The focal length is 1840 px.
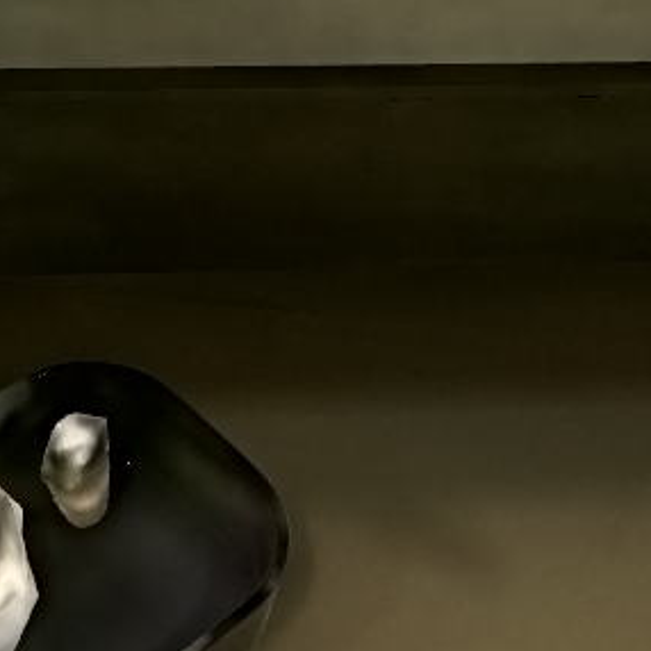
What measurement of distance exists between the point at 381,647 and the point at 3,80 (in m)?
0.262

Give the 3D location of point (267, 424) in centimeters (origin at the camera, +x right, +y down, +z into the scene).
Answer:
(-2.4, 4.0, 74.9)

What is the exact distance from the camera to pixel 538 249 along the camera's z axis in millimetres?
811

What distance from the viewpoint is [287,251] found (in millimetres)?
796

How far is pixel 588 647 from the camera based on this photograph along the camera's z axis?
2.270 feet

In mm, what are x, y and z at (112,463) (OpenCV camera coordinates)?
(-84, 54, 721)

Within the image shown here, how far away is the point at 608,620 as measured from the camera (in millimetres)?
700

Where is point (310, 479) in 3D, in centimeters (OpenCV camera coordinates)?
(-0.6, 6.1, 73.3)

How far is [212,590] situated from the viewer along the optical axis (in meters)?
0.687

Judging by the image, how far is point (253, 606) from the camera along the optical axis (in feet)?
2.073

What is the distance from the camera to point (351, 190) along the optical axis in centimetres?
77.1

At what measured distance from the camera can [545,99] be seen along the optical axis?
0.742m

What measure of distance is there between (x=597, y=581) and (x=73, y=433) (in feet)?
0.691

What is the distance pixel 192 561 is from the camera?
69.5cm
